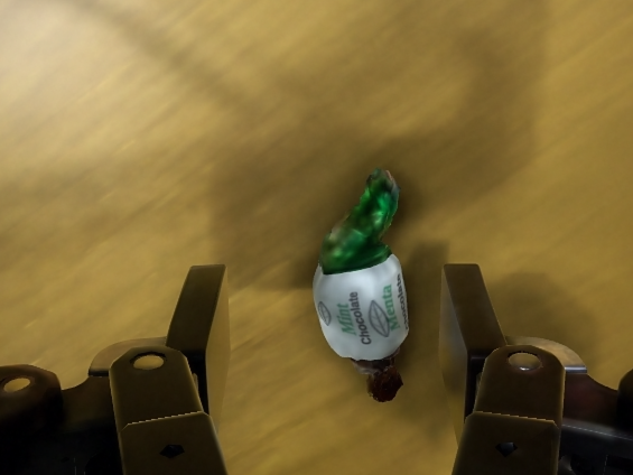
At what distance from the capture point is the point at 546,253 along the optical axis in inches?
8.35

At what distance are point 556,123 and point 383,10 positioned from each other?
0.044 m

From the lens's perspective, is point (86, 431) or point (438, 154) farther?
point (438, 154)

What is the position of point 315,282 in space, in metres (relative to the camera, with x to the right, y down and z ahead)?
(0.000, 0.010, 0.202)

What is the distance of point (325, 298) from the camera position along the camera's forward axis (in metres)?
0.199

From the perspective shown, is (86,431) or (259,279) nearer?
(86,431)

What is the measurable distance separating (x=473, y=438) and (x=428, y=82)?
10.0 cm

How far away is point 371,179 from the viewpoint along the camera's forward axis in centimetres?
20.0

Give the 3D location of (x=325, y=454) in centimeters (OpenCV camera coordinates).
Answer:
(0.2, 5.3, 23.3)

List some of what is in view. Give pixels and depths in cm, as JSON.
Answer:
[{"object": "wrapped candy", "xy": [364, 309], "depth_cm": 19.8}]

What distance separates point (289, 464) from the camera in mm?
234

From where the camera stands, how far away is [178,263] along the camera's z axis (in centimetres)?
21.5

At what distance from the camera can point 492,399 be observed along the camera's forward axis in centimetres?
13.2

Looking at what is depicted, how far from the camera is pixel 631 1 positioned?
19.1 centimetres

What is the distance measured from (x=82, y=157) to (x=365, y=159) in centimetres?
6.2

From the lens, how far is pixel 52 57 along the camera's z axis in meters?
0.198
